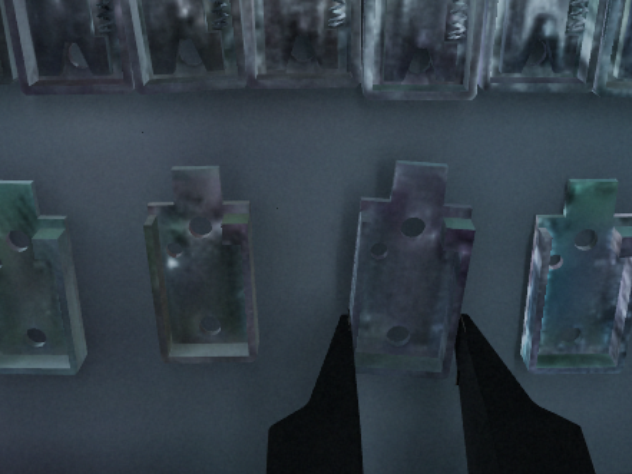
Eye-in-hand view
Planning a pinch grasp on the housing at pixel [417, 281]: how wide is it, in metres? Return JSON.
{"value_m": 0.019}
Let me know the length of the housing at pixel [417, 281]. Use metres. Return JSON.
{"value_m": 0.038}
How long would a straight line from the translucent housing at pixel [615, 255] to the housing at pixel [417, 281] be, in metres? Return JSON.
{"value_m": 0.040}
